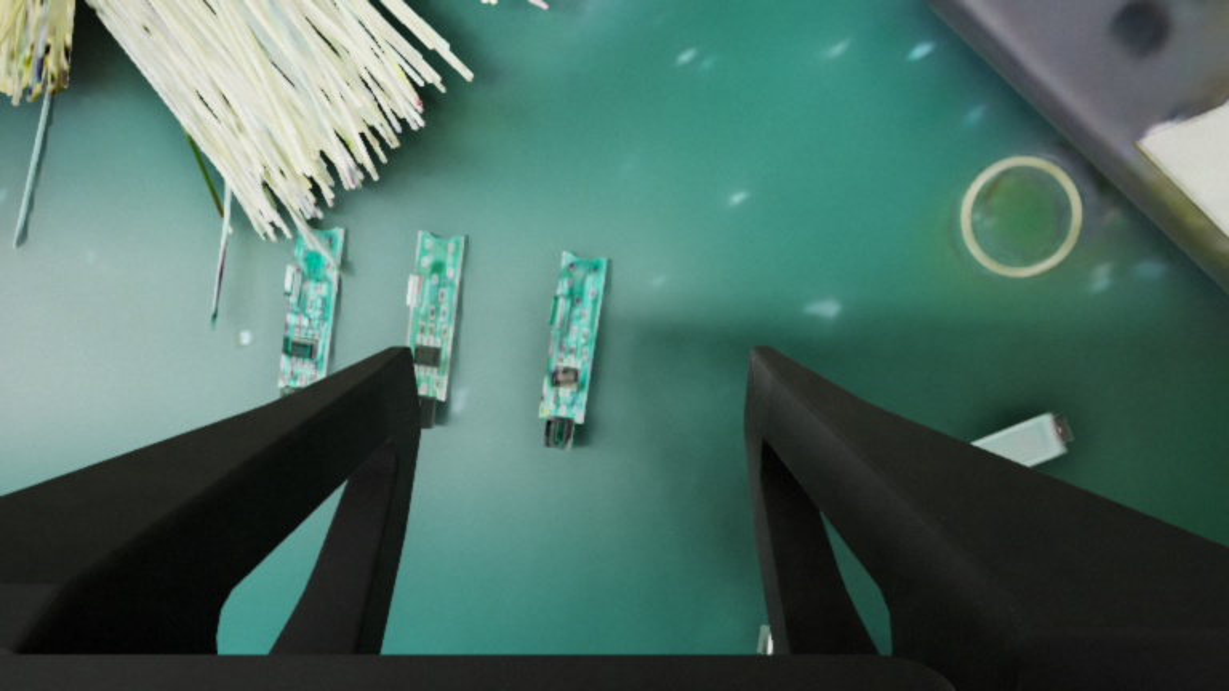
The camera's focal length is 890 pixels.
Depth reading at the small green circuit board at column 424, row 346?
The camera is 16.6 centimeters from the small green circuit board at column 424, row 346.

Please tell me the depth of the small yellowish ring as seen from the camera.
It's roughly 16.3 centimeters from the lens.

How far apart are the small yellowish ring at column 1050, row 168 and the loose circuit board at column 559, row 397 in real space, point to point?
roughly 10.0 centimeters

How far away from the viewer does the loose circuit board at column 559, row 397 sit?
Maybe 16.7 centimeters.

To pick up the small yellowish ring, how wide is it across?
It measures about 2.2 centimeters.

